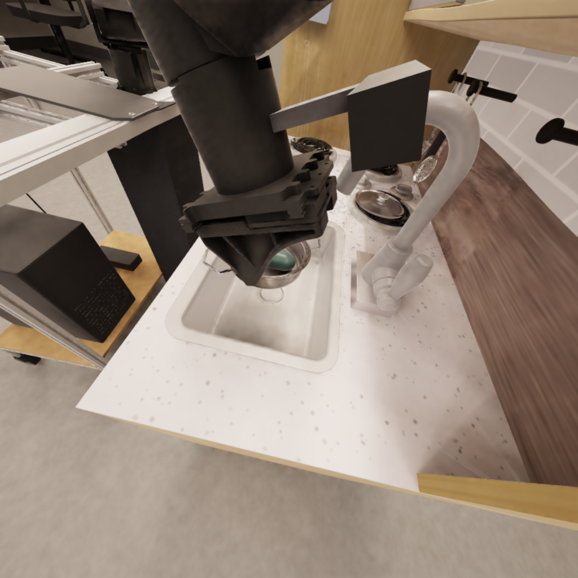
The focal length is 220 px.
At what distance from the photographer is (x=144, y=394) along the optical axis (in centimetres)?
18.4

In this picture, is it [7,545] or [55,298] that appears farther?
[7,545]

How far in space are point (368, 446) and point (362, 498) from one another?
0.67 meters

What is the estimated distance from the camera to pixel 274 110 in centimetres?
11.9

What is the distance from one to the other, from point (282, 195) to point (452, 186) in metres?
0.16

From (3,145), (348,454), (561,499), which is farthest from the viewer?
(3,145)

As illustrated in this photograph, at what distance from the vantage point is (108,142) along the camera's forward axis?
0.32m

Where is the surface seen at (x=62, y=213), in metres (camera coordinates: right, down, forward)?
(-1.169, -0.392, 1.130)

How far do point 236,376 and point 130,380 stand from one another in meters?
0.09

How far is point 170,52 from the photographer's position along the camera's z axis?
0.10 meters

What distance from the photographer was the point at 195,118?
0.11 meters

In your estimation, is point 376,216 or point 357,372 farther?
point 376,216

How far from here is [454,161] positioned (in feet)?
0.56

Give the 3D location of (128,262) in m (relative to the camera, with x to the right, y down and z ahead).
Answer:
(-0.552, -0.092, 0.756)

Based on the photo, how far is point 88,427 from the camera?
0.64m

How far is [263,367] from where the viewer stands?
21.3 centimetres

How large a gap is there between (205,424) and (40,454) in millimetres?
799
